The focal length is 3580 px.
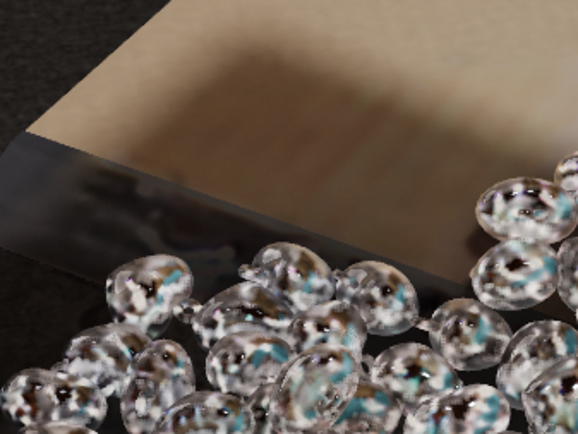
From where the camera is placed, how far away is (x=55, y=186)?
0.662 meters

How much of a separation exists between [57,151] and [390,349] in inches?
3.42

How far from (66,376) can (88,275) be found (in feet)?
0.140

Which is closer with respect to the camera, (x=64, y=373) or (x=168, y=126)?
(x=64, y=373)

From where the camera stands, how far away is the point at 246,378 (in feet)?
1.991

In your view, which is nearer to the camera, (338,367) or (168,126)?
(338,367)

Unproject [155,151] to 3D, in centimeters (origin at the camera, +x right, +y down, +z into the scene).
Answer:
(-2.5, -1.2, 66.5)

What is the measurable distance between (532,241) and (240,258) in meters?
0.055

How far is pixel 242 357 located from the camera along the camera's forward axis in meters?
0.607

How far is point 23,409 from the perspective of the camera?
1.984 feet

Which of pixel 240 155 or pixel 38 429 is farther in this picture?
pixel 240 155

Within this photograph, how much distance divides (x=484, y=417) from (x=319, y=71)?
105 mm

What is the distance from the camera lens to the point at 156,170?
26.02 inches

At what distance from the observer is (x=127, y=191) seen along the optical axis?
65.7 cm

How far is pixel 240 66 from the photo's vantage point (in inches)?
26.83

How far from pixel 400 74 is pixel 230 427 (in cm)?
11.0

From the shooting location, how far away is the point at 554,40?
68.3 cm

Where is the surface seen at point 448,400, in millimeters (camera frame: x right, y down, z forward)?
(27, 31, 600)

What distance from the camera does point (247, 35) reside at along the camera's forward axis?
0.688 m

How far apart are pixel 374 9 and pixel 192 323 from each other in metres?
0.088

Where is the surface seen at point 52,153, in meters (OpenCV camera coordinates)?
(-0.044, -0.012, 0.666)
